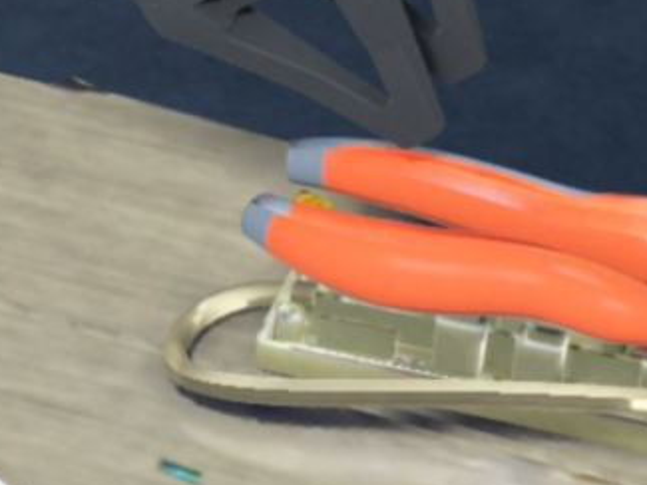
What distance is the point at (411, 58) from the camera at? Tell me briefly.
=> 858 millimetres or so.
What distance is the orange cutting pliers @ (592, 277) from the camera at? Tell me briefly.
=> 860 millimetres or so.
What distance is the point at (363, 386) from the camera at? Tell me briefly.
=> 941 millimetres or so.
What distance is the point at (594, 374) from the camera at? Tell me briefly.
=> 996 millimetres or so.
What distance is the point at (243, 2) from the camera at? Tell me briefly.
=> 859 millimetres or so.
